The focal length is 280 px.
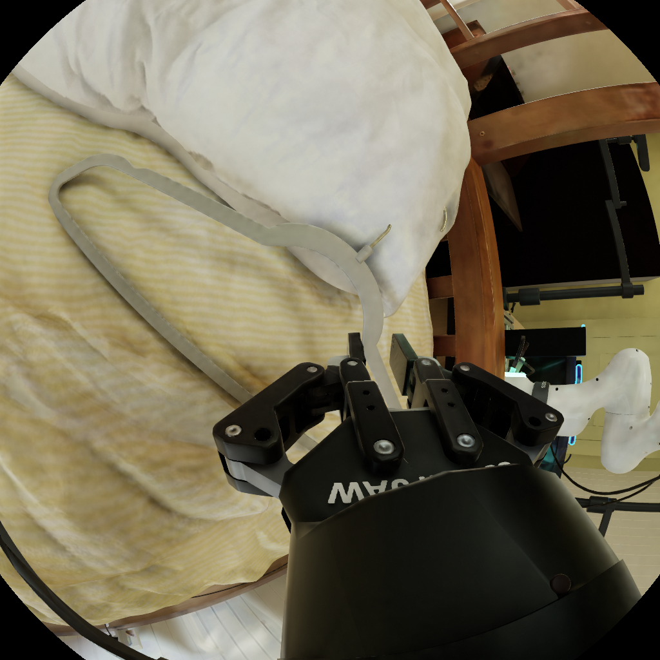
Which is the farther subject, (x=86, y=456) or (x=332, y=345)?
(x=332, y=345)

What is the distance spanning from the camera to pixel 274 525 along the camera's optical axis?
207mm

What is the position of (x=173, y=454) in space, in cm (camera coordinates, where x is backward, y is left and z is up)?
(-14.4, 9.7, -7.7)

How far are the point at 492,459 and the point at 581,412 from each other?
0.54 meters

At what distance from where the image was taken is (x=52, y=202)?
122 millimetres

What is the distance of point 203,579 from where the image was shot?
14.7 cm

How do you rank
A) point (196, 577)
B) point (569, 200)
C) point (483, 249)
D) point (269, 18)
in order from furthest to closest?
point (569, 200) > point (483, 249) > point (196, 577) > point (269, 18)

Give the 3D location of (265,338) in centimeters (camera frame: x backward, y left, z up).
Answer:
(-24.1, 5.6, -0.7)

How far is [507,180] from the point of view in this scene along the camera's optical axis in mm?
1159

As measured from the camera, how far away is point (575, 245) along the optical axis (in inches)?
46.61

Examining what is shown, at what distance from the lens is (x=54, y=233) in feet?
0.41

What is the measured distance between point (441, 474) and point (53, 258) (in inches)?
9.50

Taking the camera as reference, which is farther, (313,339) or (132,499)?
(313,339)

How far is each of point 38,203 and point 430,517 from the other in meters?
0.28

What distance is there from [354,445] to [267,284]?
7.53 inches

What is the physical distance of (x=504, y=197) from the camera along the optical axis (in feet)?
3.30

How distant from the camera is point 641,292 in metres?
0.38
